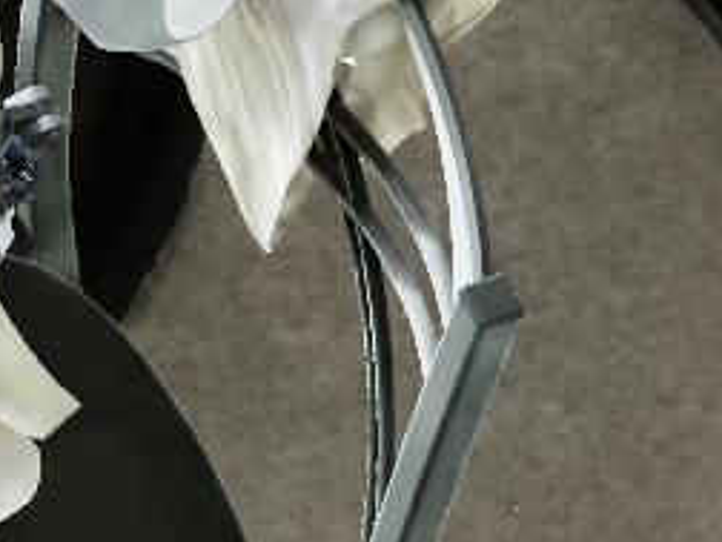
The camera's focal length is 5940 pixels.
The spot at pixel 193,379 — depth?
=> About 381 cm.
Is it more than 700 cm from the camera to the spot at pixel 597,256?
=> No.
Find the real distance, not the image one, between the spot at pixel 525,78 and the spot at pixel 597,256.
=> About 14 cm.
